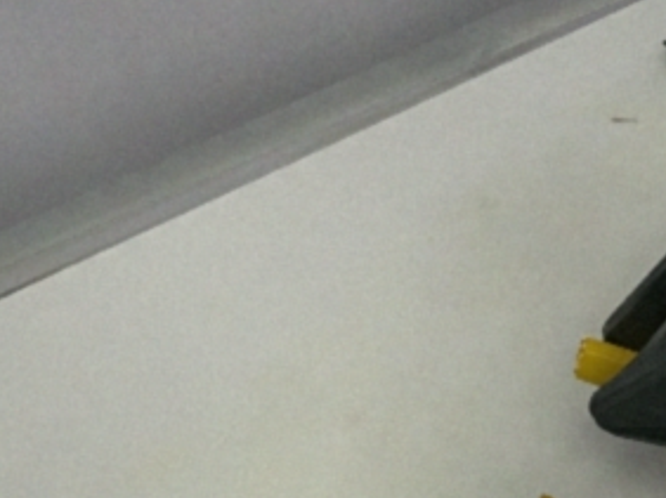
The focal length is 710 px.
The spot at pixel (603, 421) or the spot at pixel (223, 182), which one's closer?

The spot at pixel (603, 421)

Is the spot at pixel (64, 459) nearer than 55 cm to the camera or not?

Yes

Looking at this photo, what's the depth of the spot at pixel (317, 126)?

37.9 cm

